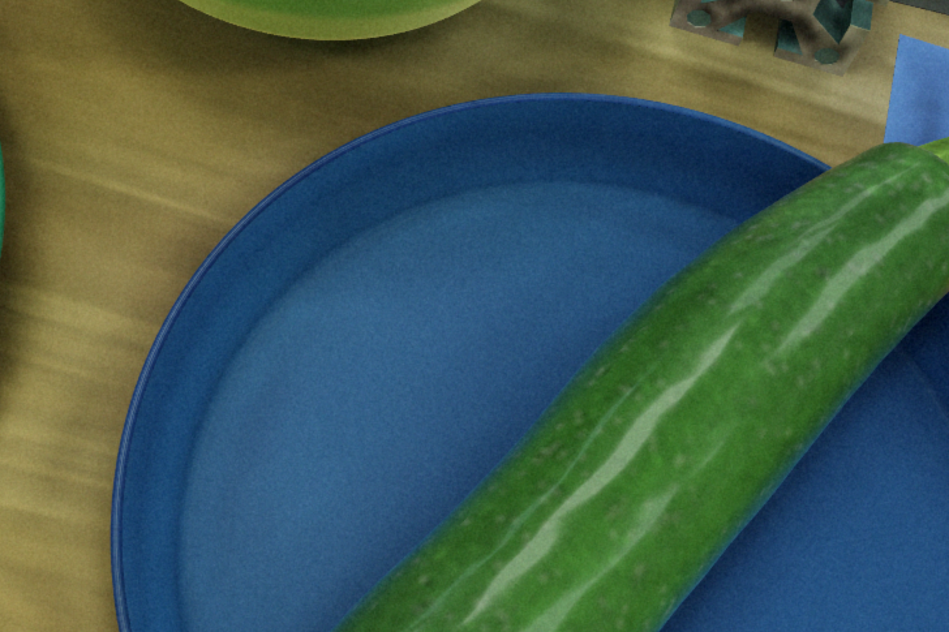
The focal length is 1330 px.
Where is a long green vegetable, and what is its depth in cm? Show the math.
Pixel: (765, 308)
Edge pixels: (555, 396), (722, 554)
Apparent size = √((722 − 555)² + (554 − 396)²) = 230 px
Actual size ≈ 4.0 cm
Distance from the camera = focal length × actual size ÷ apparent size = 1330 × 4.0 ÷ 230 = 23.1 cm
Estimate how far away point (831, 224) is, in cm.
24.7
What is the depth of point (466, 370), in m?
0.273
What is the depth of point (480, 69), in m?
0.313
